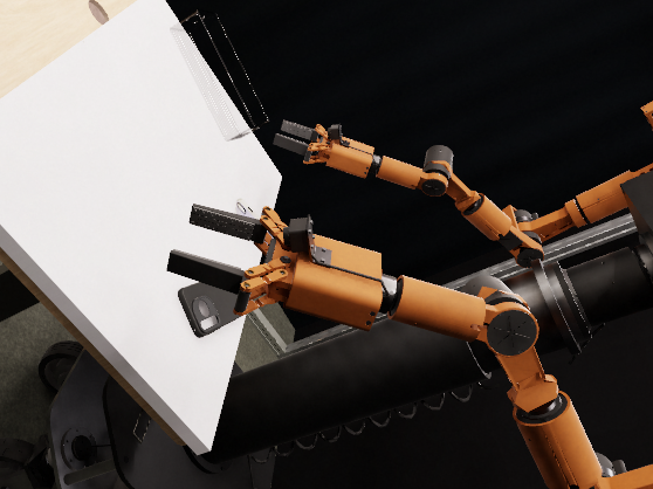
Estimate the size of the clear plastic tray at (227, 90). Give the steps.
True span ≈ 26.1 cm
Edge pixels: (189, 15), (249, 134)
Span in pixels = sqrt((249 - 189)^2 + (134 - 15)^2) = 133 px
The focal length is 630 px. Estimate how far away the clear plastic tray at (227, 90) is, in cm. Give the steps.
Depth = focal length * true span / span in pixels = 630 * 26.1 / 133 = 123.6 cm
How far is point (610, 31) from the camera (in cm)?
205.9
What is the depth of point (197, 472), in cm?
124.6
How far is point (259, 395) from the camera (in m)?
1.194
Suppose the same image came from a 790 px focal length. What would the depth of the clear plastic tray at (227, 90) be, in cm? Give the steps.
Depth = focal length * true span / span in pixels = 790 * 26.1 / 133 = 155.0 cm
